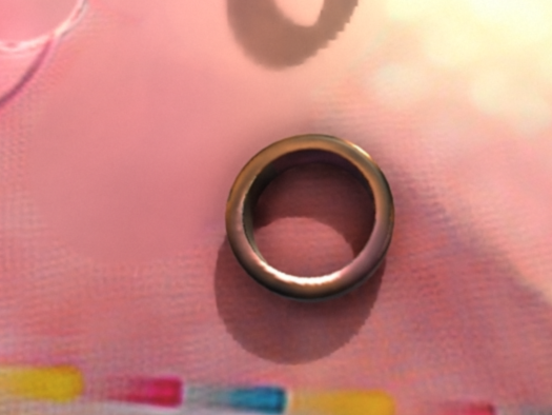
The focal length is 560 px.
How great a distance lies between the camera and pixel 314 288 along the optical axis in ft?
0.34

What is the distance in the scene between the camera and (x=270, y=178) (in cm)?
11.8

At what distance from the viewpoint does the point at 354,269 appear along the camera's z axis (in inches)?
4.08

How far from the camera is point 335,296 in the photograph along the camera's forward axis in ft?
0.35
